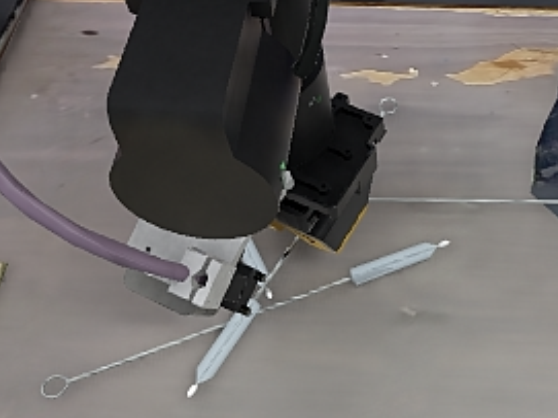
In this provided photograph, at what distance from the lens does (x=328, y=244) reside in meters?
0.404

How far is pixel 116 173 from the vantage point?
266 millimetres

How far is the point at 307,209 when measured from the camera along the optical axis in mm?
376

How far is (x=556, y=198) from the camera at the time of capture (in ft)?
1.525

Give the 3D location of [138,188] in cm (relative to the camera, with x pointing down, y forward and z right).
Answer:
(-0.7, 27.1, -4.6)

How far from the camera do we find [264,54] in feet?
0.900

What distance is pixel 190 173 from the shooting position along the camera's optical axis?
25.9 centimetres

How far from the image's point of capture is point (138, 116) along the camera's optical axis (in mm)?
241

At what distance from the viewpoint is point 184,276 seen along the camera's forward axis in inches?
13.01

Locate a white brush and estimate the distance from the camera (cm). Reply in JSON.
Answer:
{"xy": [237, 322], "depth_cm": 43.9}
